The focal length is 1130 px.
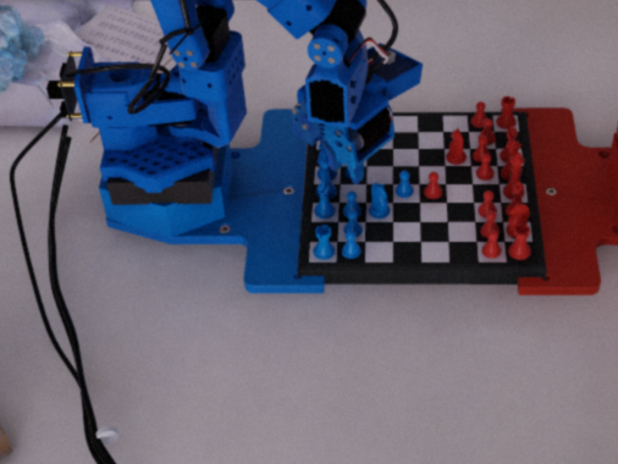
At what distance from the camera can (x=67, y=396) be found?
81.3cm

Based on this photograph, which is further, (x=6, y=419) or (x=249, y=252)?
(x=249, y=252)

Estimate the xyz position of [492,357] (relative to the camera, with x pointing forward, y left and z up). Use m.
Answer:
(0.816, -0.134, -0.091)

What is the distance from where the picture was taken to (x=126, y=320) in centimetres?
85.9

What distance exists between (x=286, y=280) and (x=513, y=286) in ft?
0.573

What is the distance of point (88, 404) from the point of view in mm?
787

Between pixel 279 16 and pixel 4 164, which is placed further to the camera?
pixel 4 164

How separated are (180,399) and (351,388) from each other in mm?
122

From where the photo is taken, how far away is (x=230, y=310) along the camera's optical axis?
86.1cm

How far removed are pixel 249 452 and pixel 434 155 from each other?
0.312m

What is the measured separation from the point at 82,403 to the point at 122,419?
3.1 centimetres

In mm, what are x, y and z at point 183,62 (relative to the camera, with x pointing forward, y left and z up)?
(793, 88, 119)

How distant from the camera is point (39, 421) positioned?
0.799 metres

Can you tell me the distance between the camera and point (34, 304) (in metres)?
0.876

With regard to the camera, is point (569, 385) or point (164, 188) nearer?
point (569, 385)

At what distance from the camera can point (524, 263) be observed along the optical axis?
0.856 m

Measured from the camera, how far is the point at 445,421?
2.558 feet
